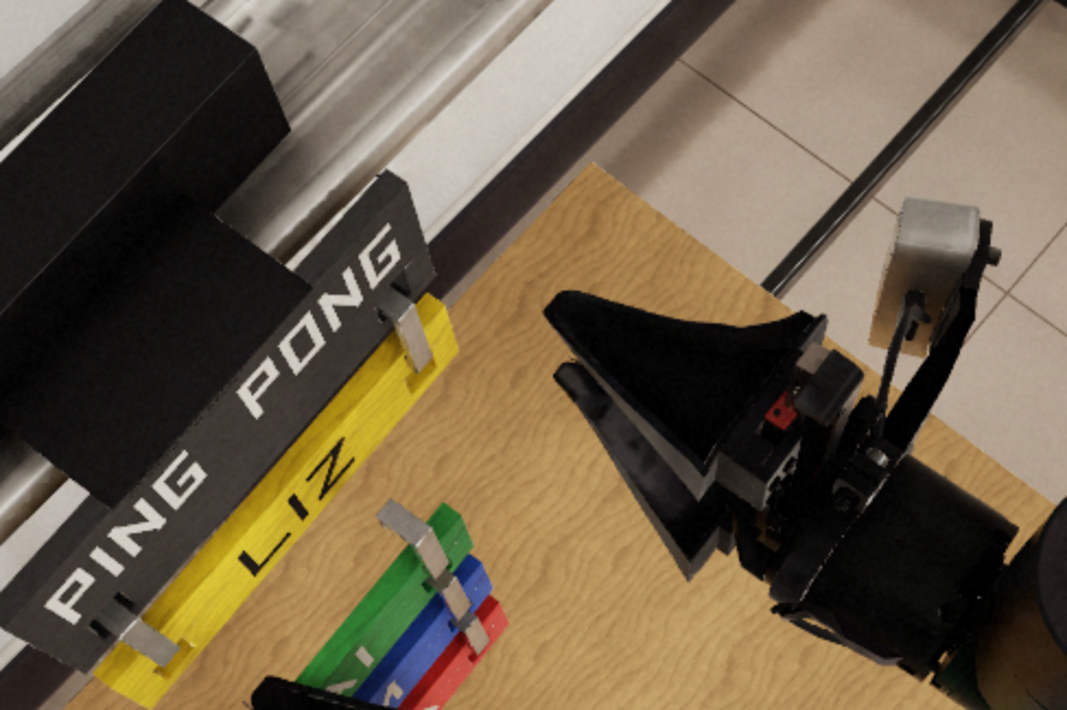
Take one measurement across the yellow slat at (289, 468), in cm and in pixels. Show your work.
Physical span ≈ 15.9 cm
Opposite edges: (105, 683), (436, 299)
Span in pixels = √((436 - 105)² + (683 - 299)²) = 507 px
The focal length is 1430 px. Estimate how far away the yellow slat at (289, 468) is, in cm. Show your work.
Depth = focal length · physical span / span in pixels = 1430 · 15.9 / 507 = 44.8 cm
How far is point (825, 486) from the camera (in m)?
0.422
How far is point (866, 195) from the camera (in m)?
1.243
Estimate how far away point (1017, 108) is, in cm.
153.7
